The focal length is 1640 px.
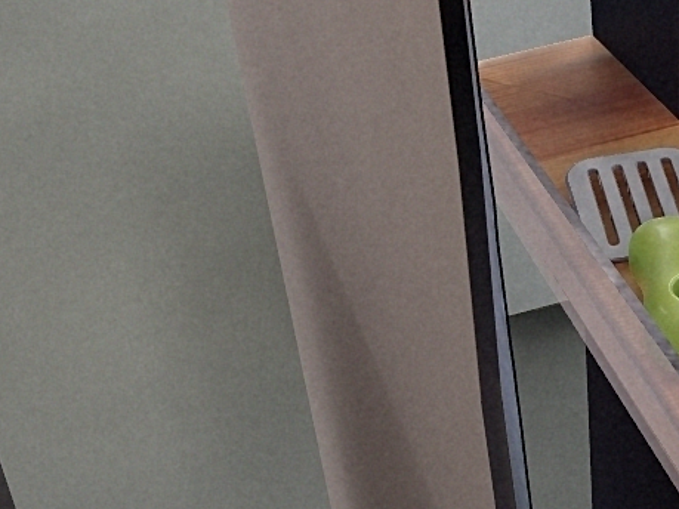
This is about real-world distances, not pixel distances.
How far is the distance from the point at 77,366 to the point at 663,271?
3.327 ft

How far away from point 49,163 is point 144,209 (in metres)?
0.15

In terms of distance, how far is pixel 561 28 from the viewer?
3.580 ft

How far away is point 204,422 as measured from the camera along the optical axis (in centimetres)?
122.5

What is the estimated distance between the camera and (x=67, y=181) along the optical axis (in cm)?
157.8

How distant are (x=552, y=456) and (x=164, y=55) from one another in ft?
2.70

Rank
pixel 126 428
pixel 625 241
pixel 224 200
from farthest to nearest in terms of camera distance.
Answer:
pixel 224 200 → pixel 126 428 → pixel 625 241

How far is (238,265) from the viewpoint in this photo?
140.3 cm

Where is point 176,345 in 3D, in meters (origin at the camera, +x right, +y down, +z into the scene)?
(-0.128, 0.072, 1.316)

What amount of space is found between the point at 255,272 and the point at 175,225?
12.2 cm

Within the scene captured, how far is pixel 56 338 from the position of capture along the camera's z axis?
135.2 centimetres

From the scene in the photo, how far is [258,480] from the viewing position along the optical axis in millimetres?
1159

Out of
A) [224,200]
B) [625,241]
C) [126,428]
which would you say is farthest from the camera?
[224,200]

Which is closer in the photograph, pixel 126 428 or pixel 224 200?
pixel 126 428

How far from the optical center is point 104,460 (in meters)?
1.21

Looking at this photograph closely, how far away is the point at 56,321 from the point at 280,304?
0.19 m

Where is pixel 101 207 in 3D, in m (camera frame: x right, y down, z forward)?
(-0.217, -0.043, 1.524)

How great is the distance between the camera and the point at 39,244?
58.44 inches

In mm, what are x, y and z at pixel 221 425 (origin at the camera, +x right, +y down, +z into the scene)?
(-86, 125, 1219)

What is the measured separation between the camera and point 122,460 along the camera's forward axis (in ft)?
3.94

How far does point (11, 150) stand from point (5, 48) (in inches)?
10.15
